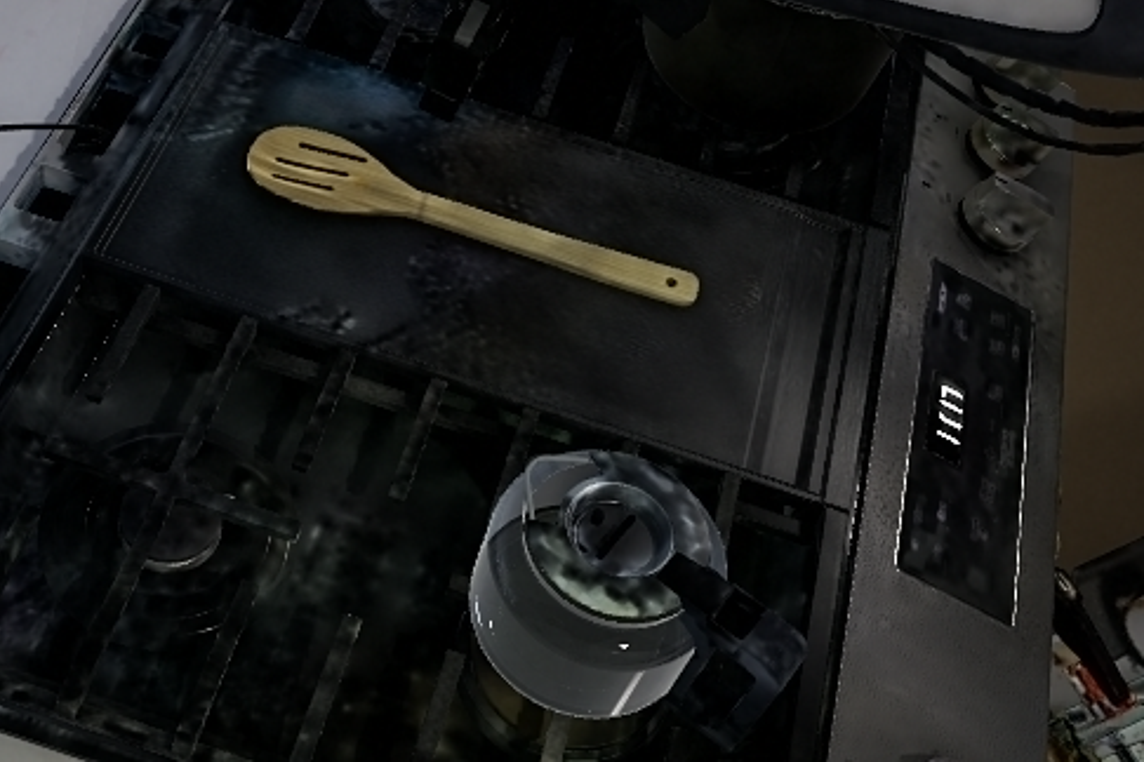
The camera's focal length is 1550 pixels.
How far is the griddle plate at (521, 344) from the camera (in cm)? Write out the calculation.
Physical span: about 47.8 cm
Edge pixels: (151, 139), (868, 378)
Span in the image = sqrt((868 - 151)^2 + (378 - 139)^2) = 756 px
Distance = focal length * physical span / span in the image = 1550 * 47.8 / 756 = 98.0 cm
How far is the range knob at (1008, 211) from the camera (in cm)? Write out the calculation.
Physical span: about 5.2 cm
Edge pixels: (979, 182), (1033, 236)
Span in the image = sqrt((1033 - 979)^2 + (236 - 182)^2) = 76 px
Distance = focal length * physical span / span in the image = 1550 * 5.2 / 76 = 106.1 cm
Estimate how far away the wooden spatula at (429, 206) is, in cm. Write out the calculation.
Physical span: about 29.9 cm
Edge pixels: (252, 147), (696, 295)
Span in the image = sqrt((696 - 252)^2 + (295 - 147)^2) = 468 px
Distance = focal length * physical span / span in the image = 1550 * 29.9 / 468 = 99.0 cm
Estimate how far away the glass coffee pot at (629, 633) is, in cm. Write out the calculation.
Physical span: about 15.7 cm
Edge pixels: (493, 512), (769, 703)
Span in the image = sqrt((769 - 493)^2 + (703 - 512)^2) = 336 px
Distance = focal length * physical span / span in the image = 1550 * 15.7 / 336 = 72.4 cm
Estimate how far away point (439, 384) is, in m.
0.91
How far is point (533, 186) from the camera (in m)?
1.02
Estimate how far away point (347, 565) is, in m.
0.88
